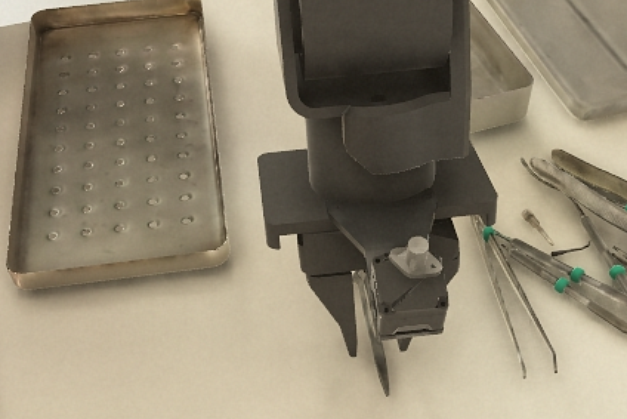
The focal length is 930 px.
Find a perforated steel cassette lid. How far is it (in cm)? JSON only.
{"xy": [203, 237], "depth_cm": 55.0}
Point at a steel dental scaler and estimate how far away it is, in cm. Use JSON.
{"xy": [620, 270], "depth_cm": 51.4}
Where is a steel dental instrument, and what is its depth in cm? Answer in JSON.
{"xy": [550, 261], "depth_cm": 52.1}
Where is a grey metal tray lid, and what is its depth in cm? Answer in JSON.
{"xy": [574, 15], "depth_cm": 66.9}
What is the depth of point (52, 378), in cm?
48.9
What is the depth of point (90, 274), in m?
0.522
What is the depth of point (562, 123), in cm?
60.9
